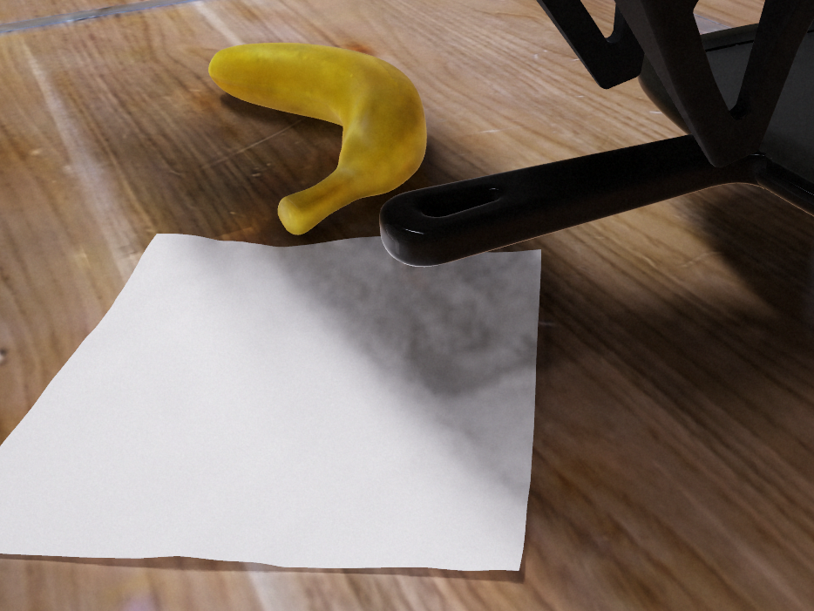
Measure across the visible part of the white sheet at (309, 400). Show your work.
Actual size ≈ 14.9 cm
Edges: (45, 389), (534, 410)
Apparent size = √((534 − 45)² + (410 − 389)²) = 489 px
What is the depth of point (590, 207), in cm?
28.1
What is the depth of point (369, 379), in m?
0.303
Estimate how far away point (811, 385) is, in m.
0.298
